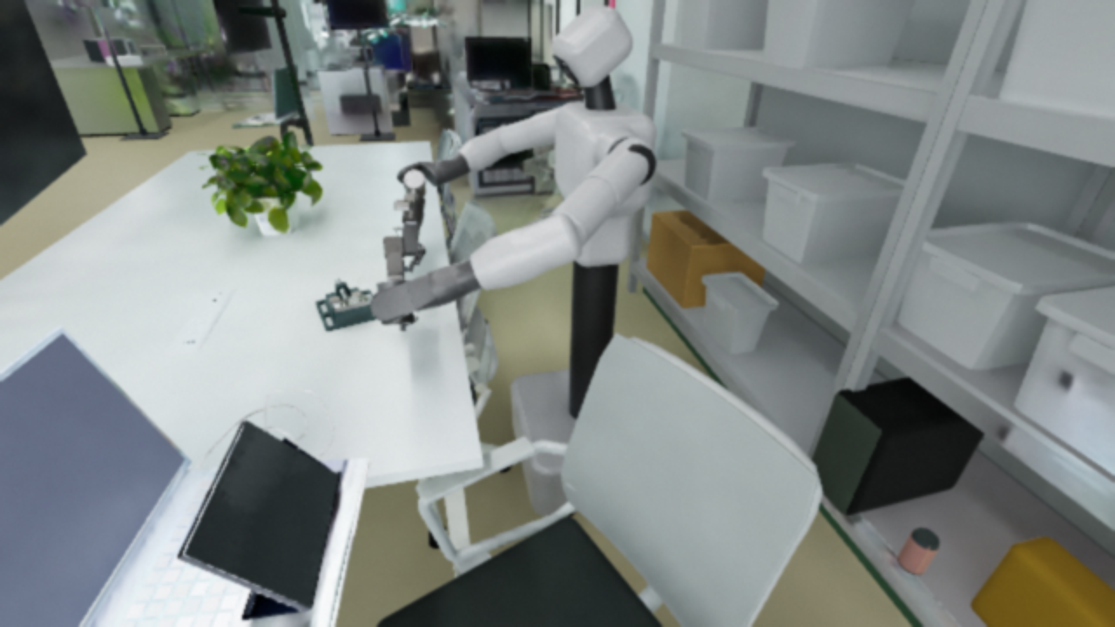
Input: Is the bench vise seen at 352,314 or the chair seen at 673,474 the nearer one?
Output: It looks like the chair is nearer.
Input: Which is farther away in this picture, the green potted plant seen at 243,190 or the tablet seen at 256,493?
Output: The more distant is the green potted plant.
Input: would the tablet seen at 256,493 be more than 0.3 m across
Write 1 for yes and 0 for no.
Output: 0
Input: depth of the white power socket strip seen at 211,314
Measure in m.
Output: Looks like 1.28 m.
